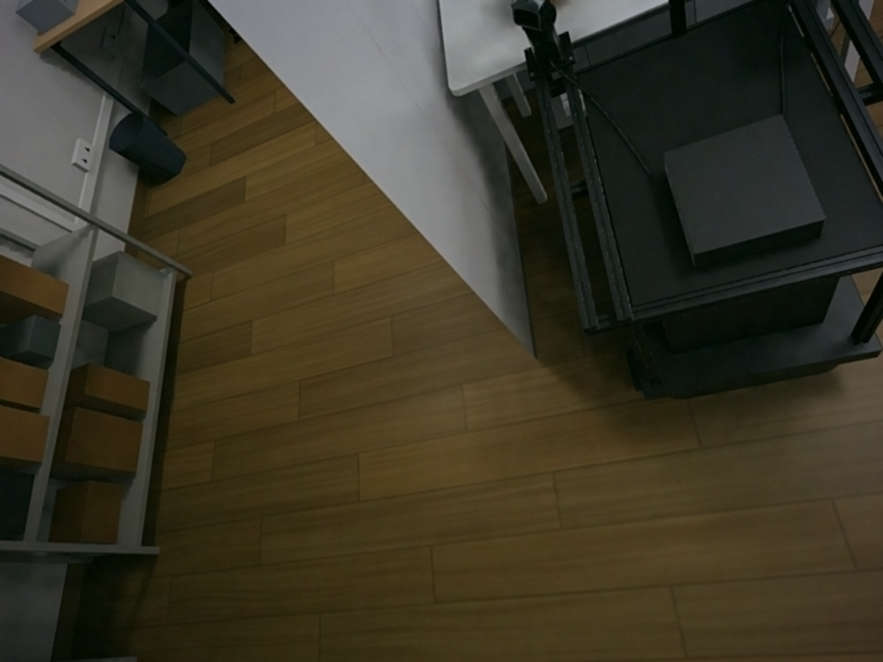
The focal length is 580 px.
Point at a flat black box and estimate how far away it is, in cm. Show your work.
Location: (756, 171)
Opposite edges: (726, 131), (763, 252)
Size in the image = sqrt((763 - 726)^2 + (252 - 131)^2) = 127 px
True size ≈ 27.0 cm
Depth = focal length * true size / size in the image = 580 * 27.0 / 127 = 123.3 cm
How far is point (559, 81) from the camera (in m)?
1.534
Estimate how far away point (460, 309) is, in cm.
230.3
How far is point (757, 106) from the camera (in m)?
1.264
